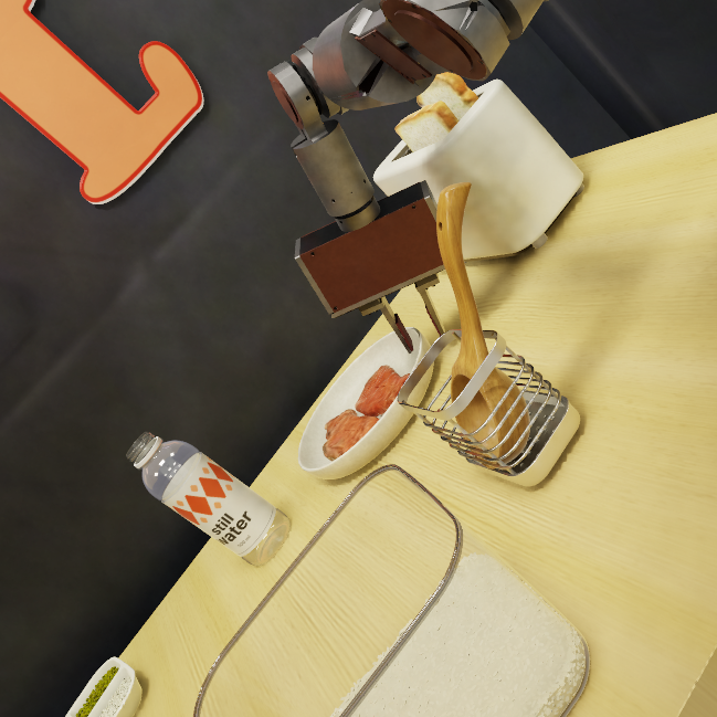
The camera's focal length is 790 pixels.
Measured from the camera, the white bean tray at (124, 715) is 33.9 inches away.
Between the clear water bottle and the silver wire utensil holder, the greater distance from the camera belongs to the clear water bottle.
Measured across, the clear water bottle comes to 2.6 inches.
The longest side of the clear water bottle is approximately 7.7 inches.
